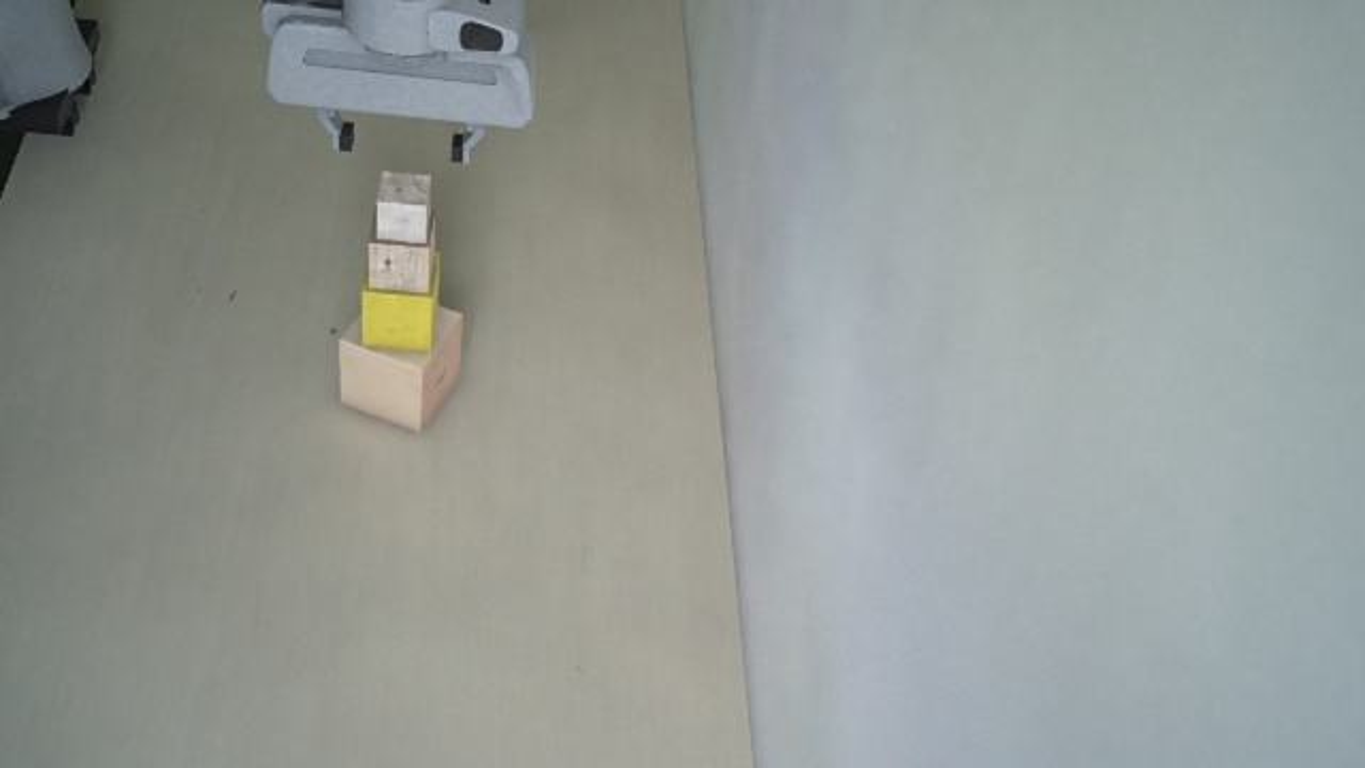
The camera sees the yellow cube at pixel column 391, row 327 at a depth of 1.36 m.
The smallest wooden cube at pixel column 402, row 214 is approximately 0.04 m in width.
